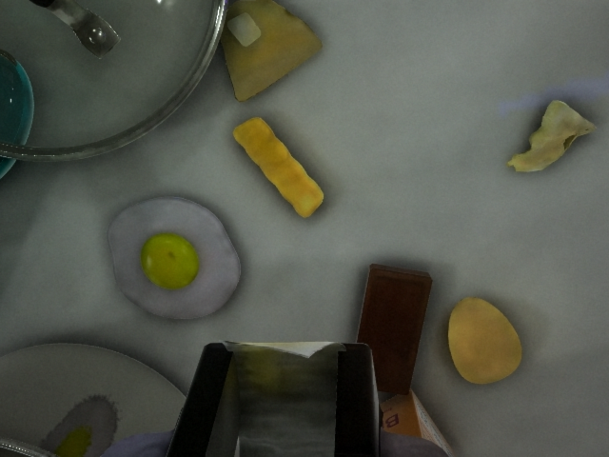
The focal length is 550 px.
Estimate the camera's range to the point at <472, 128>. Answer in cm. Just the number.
26.8
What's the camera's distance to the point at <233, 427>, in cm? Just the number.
11.7
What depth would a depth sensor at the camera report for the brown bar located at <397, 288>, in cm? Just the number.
27.9
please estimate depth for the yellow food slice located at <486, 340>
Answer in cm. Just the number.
28.3
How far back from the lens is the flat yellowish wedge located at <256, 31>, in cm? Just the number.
25.8
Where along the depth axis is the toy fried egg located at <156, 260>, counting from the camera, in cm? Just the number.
28.3
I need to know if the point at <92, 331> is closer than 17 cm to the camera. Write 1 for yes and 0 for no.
0
